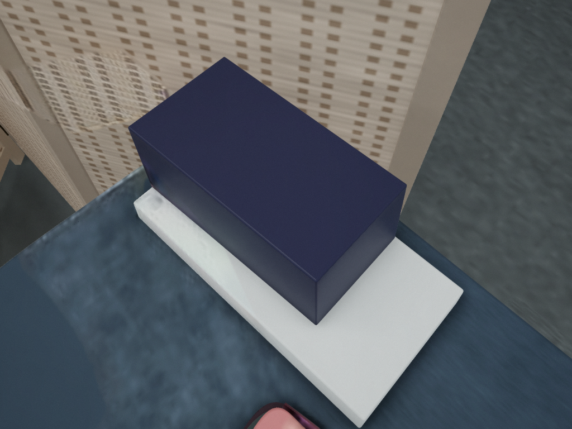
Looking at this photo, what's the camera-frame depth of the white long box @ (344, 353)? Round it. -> 40 centimeters
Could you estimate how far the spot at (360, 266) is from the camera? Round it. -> 41 centimeters
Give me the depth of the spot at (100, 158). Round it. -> 76 centimeters
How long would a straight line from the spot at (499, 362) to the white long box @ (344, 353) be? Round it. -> 13 centimeters
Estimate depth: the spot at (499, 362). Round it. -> 42 centimeters
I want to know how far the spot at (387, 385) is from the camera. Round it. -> 39 centimeters
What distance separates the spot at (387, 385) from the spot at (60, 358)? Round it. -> 25 centimeters
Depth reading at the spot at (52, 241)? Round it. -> 46 centimeters
